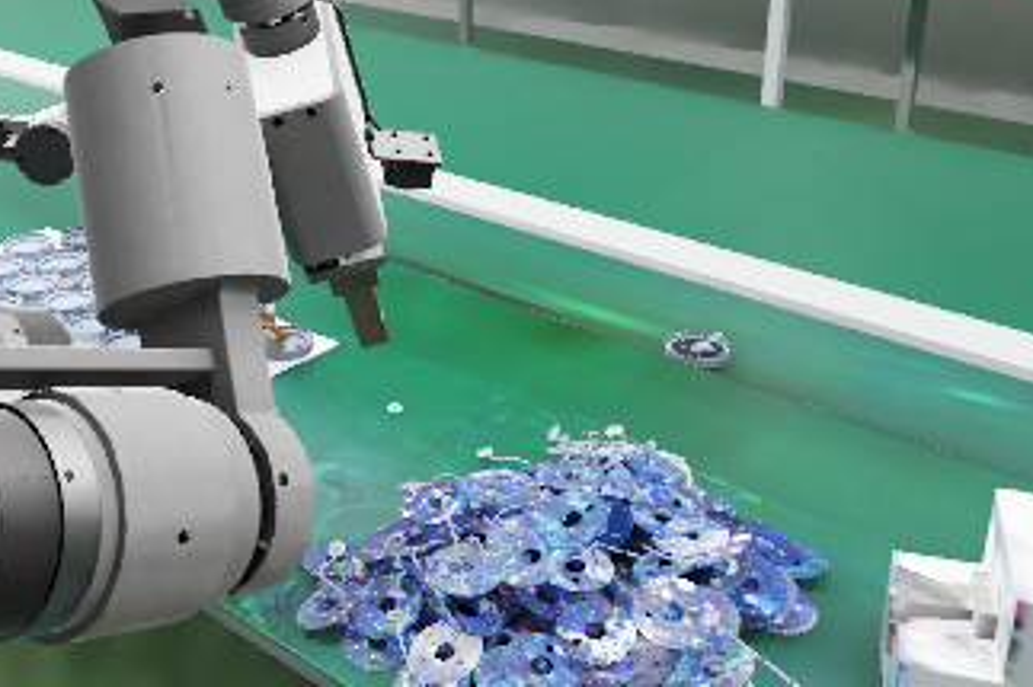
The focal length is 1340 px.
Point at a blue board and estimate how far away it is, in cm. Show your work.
Position in the image: (474, 484)
Endpoints: (460, 484), (530, 501)
Size in the image = √((530 - 460)² + (501 - 484)²) = 72 px
Real size ≈ 5.5 cm
Distance = focal length · real size / size in the image = 1340 · 5.5 / 72 = 102.4 cm
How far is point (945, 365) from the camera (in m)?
1.370
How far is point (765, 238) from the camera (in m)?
1.660
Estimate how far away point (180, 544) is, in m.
0.401
